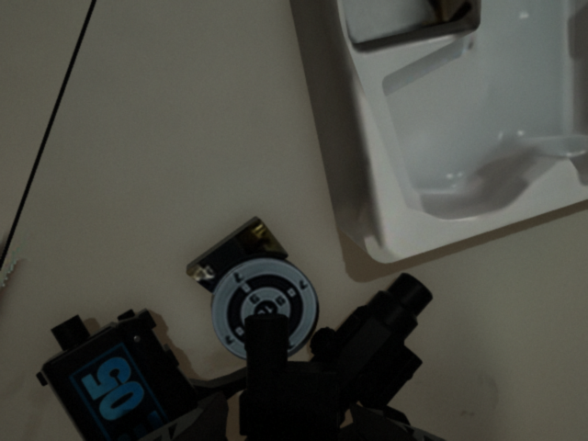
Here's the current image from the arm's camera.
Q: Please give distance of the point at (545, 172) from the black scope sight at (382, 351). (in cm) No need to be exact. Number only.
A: 10
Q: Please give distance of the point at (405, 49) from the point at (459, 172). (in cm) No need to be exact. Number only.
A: 6
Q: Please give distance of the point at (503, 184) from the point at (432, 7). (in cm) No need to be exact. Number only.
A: 8
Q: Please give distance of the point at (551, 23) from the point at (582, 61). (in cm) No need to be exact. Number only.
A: 2
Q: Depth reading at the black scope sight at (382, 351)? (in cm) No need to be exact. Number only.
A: 15
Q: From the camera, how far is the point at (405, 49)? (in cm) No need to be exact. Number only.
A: 14
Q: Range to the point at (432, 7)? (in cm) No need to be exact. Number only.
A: 15
